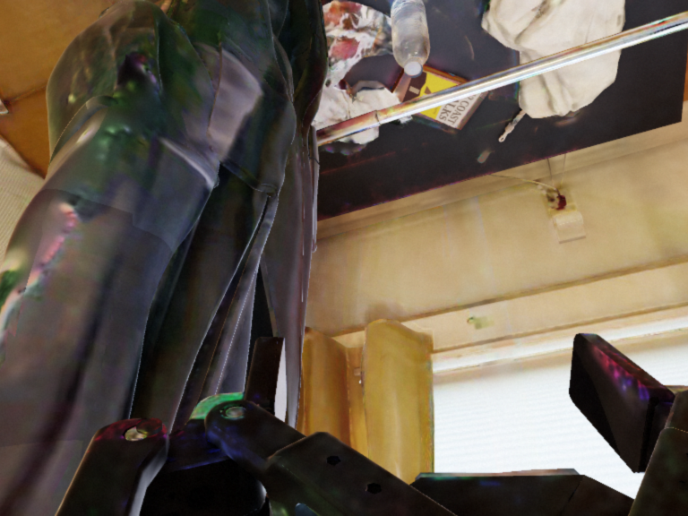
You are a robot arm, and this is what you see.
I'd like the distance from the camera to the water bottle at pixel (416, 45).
0.874 metres
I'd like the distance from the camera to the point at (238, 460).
0.099 metres
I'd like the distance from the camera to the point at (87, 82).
0.441 metres
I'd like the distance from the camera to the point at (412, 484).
0.095 metres
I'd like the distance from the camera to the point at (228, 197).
0.492 metres
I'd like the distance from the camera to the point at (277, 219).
0.591 metres
